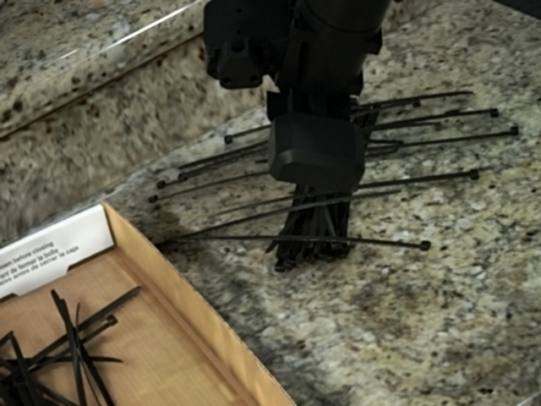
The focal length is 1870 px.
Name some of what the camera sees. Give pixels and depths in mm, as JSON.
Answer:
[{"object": "zip tie", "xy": [180, 178], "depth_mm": 1370}]

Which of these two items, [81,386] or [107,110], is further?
[107,110]

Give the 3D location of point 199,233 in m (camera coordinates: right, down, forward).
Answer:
(-0.052, 0.022, 1.366)

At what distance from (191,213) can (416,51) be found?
251 mm

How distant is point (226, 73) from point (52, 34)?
0.924ft

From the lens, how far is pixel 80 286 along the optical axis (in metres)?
1.36

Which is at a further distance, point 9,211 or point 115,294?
point 9,211

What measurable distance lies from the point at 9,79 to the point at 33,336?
213mm

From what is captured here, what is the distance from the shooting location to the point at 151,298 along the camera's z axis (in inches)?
51.96

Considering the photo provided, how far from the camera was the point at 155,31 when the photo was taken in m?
1.44

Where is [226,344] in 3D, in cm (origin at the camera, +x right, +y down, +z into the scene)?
(-2.8, 9.1, 120.2)

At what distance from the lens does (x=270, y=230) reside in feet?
4.45

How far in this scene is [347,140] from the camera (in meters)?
1.23

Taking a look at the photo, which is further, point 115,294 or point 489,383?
point 115,294

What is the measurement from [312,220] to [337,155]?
11.8 centimetres

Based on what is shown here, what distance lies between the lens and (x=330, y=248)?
1298mm

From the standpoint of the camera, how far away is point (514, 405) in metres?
1.12

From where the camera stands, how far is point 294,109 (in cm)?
125.6
